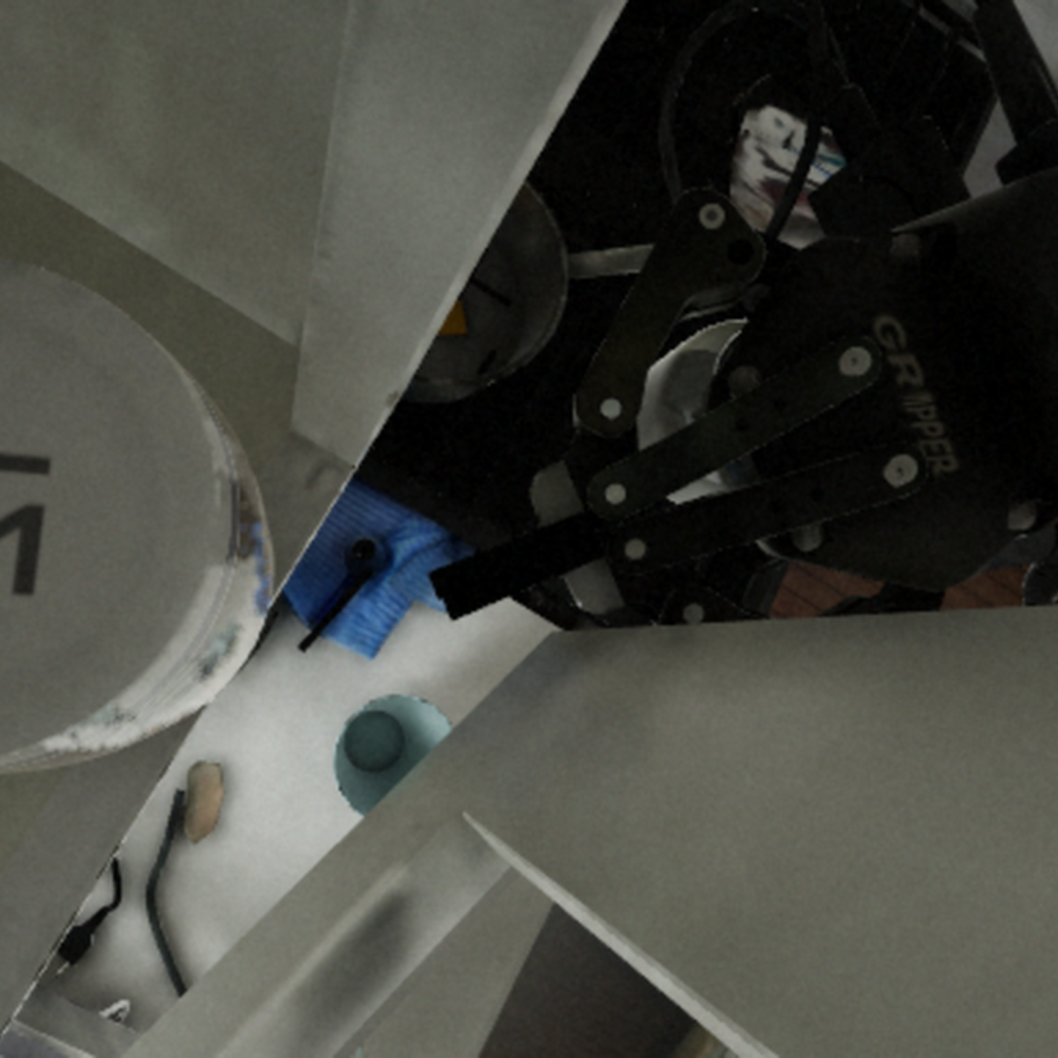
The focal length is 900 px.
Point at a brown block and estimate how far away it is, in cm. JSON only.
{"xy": [205, 814], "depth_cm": 69.3}
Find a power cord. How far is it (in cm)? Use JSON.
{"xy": [84, 932], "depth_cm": 66.1}
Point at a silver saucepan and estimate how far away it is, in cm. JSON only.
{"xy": [527, 260], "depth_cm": 74.4}
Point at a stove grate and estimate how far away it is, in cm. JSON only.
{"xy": [960, 28], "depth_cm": 92.7}
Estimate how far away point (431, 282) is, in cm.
12.1
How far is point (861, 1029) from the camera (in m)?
0.067
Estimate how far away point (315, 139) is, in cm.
14.3
